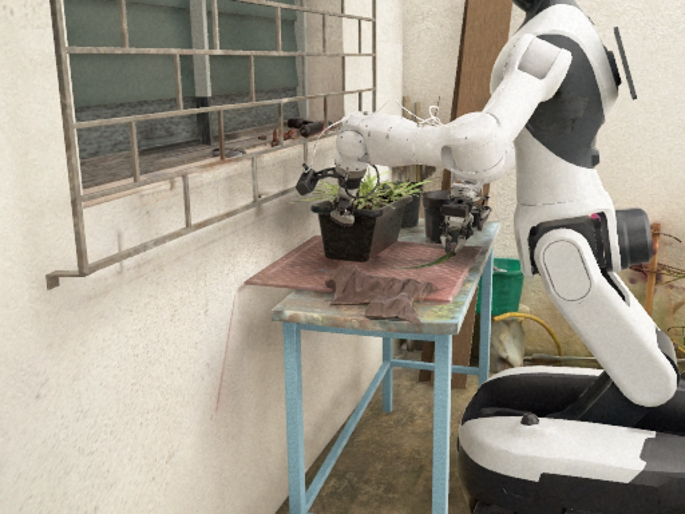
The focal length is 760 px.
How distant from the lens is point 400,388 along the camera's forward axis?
3.08 m

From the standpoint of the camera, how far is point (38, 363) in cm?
124.3

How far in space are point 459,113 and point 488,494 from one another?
1.54m

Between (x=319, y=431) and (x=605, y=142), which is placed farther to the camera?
(x=605, y=142)

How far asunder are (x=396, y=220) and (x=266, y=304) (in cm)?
44.3

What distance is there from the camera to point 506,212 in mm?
3214

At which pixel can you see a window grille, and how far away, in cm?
(268, 197), 186.3 cm

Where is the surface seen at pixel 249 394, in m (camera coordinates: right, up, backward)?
(-0.245, -0.362, -2.009)

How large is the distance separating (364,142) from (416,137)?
0.499 feet

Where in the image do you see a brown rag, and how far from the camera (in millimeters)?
[379, 292], 1767 millimeters

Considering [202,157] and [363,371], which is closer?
[202,157]

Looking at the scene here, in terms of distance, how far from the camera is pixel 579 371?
227.7 centimetres

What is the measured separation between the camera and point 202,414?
5.825 ft

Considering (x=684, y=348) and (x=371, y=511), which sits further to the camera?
(x=684, y=348)

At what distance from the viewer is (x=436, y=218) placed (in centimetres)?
230.1

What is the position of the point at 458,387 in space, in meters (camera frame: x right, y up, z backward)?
(0.465, -0.524, -3.059)

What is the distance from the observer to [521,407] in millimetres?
2298

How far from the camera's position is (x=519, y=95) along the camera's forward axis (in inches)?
62.10

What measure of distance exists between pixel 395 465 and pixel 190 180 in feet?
4.25

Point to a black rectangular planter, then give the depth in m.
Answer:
(373,240), 1.955 m
